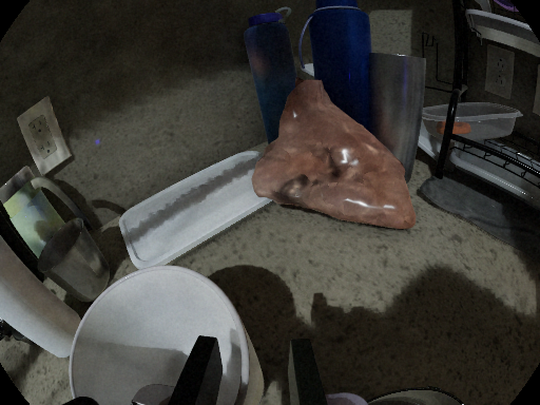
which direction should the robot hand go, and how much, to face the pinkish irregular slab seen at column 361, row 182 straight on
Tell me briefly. 4.3 inches to the right and 2.6 inches up, roughly.
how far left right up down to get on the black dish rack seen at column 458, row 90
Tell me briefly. Just 12.0 inches to the right and 8.8 inches up.
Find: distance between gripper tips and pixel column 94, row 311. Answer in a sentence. It's 4.0 inches.
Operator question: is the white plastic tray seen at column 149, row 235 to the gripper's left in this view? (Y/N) Y
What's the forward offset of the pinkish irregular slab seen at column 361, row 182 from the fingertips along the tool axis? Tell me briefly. 6.5 inches more.
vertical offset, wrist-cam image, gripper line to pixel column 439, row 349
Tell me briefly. Approximately 2.6 inches down.
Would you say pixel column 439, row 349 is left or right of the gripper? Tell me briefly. Looks like right.
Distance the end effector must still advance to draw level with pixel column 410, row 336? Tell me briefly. Pixel column 410, row 336: 2.1 inches.
